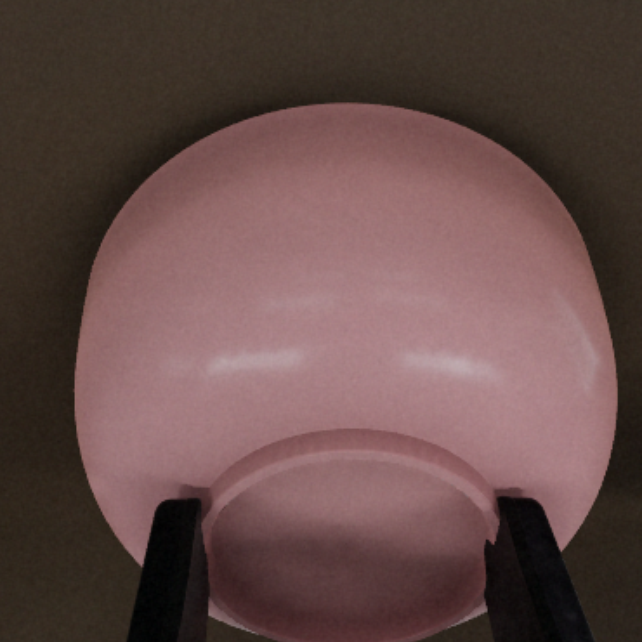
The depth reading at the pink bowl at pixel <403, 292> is 3.5 inches.
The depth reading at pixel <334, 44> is 4.8 inches.
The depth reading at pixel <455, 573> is 4.3 inches.
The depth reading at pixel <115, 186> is 5.4 inches.
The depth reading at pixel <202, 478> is 3.8 inches.
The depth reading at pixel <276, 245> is 3.6 inches.
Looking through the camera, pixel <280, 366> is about 3.5 inches away.
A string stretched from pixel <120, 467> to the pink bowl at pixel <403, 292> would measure 2.2 inches.
